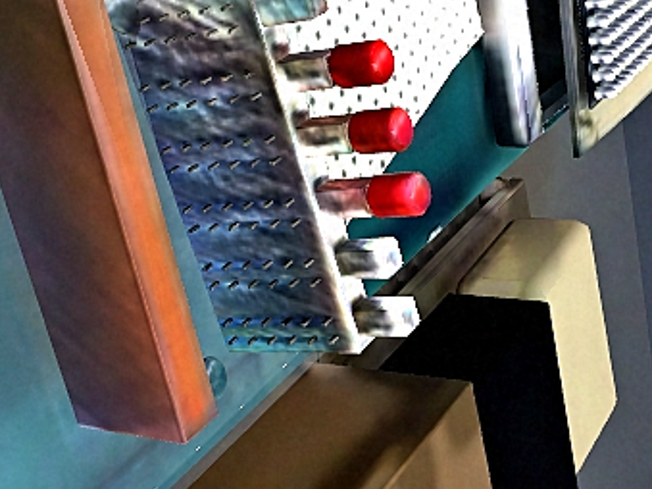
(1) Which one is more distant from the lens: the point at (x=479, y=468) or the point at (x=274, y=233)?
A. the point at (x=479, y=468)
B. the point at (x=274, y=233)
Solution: A
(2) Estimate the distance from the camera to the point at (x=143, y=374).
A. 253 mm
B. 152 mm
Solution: A
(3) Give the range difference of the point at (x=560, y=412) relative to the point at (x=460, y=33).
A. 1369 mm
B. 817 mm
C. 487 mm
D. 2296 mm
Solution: A
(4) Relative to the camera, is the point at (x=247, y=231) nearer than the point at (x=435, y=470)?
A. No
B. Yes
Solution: B
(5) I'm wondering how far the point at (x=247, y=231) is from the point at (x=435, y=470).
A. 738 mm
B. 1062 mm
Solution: B
